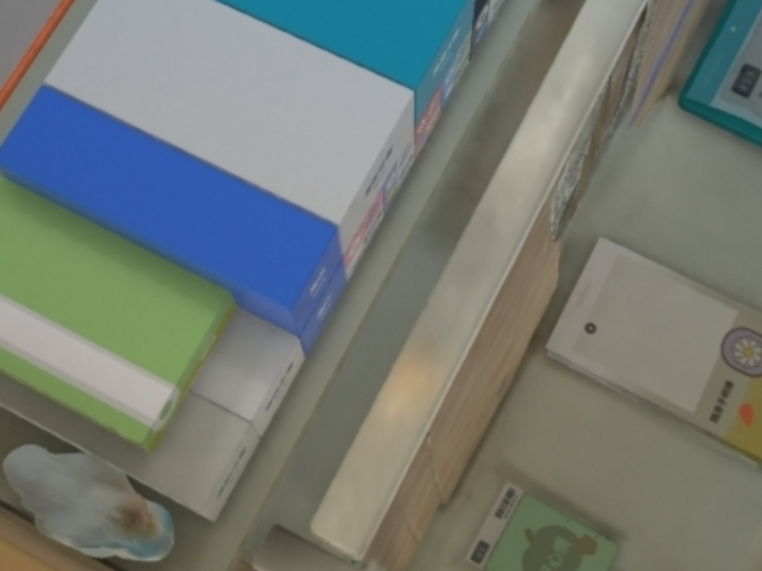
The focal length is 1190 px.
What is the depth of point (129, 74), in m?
0.671
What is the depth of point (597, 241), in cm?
110.3
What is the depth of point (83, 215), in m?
0.667
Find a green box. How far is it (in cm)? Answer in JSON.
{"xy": [123, 354], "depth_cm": 64.4}
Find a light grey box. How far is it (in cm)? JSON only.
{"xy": [237, 364], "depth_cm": 66.8}
